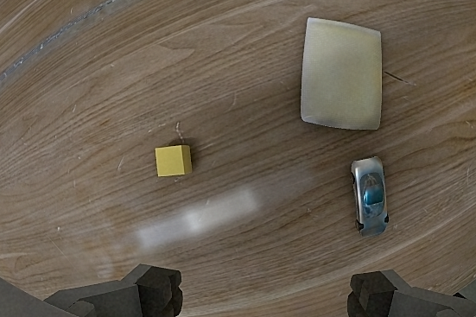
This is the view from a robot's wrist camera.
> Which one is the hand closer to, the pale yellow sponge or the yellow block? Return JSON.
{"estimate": "yellow block"}
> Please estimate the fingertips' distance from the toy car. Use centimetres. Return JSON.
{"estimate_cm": 16.3}
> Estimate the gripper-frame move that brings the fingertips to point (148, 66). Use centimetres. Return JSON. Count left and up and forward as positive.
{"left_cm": 11.8, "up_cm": 13.2, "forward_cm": 15.4}
